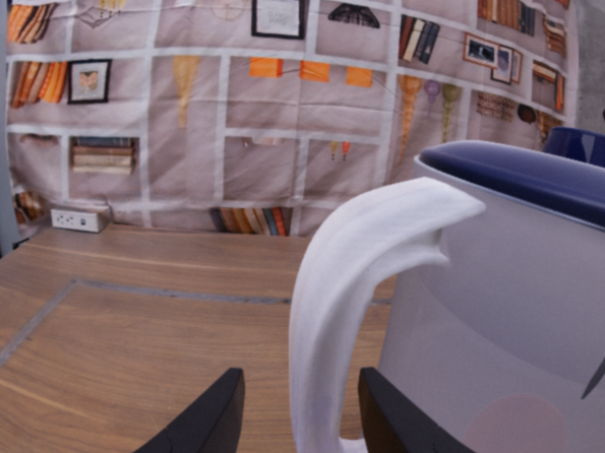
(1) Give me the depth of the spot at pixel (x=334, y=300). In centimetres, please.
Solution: Estimated at 7.2 cm.
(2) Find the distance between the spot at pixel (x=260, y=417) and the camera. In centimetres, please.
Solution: I'd estimate 27.6 cm.
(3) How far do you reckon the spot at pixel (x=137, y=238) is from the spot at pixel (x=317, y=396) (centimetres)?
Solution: Around 64.4 cm, point to point.
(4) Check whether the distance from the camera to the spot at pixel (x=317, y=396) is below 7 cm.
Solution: no
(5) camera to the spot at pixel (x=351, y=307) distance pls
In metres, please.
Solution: 0.089 m.
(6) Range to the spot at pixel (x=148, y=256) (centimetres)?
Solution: Close to 56.5 cm.
